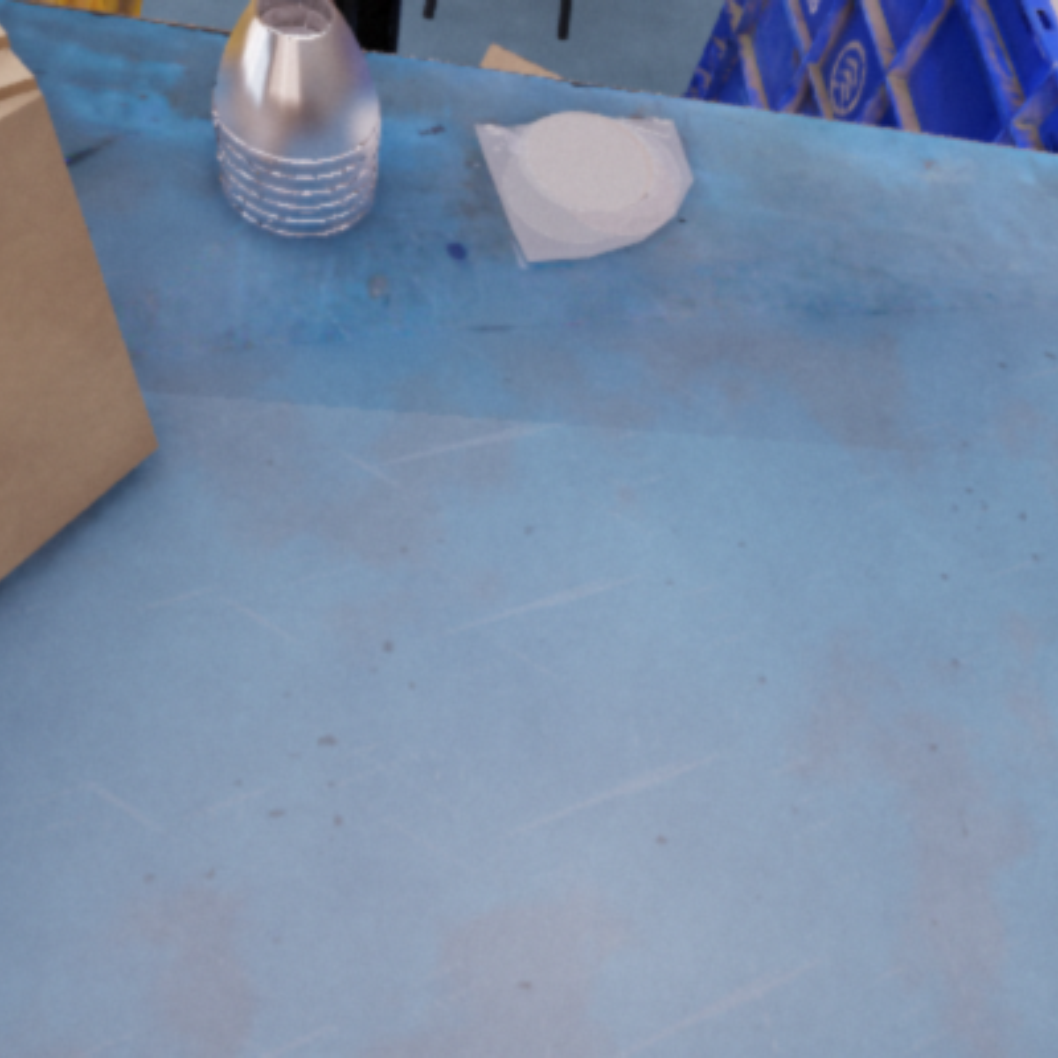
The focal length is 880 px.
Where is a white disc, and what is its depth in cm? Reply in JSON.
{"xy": [604, 175], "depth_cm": 44.1}
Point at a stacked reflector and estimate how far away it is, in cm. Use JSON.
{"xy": [331, 107], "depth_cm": 35.3}
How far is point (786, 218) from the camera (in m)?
0.470
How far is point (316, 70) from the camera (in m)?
0.342
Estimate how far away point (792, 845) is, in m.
0.326
